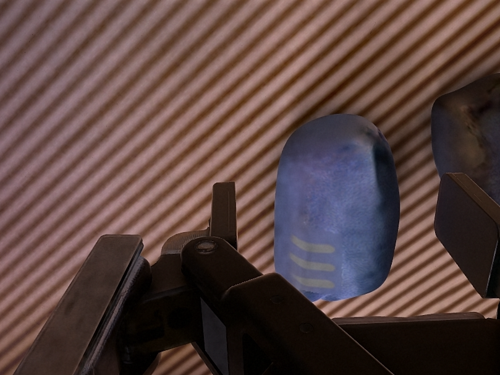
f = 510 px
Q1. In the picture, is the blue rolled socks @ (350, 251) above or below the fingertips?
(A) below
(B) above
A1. (A) below

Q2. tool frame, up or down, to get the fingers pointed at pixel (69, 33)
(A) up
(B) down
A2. (A) up

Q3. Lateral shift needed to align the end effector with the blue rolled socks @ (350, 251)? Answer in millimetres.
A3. Right by 17 millimetres

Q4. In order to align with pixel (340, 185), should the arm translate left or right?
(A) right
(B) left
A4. (A) right

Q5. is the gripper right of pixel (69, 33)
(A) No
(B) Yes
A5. (B) Yes

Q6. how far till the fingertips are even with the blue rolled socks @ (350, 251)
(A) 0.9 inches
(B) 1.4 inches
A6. (B) 1.4 inches

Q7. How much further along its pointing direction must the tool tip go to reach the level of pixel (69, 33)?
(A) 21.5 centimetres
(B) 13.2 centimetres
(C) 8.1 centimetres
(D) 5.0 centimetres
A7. (C) 8.1 centimetres

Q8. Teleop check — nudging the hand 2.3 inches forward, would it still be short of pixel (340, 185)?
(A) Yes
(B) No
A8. (B) No

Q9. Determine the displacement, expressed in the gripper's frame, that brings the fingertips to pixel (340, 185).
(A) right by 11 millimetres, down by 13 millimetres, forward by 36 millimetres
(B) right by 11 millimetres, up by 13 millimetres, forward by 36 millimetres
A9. (A) right by 11 millimetres, down by 13 millimetres, forward by 36 millimetres

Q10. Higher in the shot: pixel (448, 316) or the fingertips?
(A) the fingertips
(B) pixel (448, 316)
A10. (A) the fingertips

